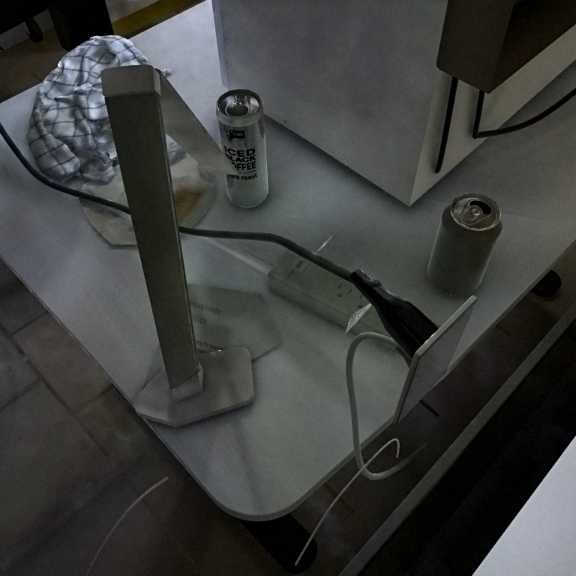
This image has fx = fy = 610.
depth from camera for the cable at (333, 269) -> 50.5 centimeters
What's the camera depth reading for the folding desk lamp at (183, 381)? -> 64.0 centimeters
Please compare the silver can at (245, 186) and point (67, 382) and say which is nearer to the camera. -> the silver can at (245, 186)
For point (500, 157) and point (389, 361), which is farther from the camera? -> point (500, 157)
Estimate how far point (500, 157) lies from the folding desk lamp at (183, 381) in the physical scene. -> 56.3 centimeters
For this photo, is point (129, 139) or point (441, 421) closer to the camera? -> point (129, 139)
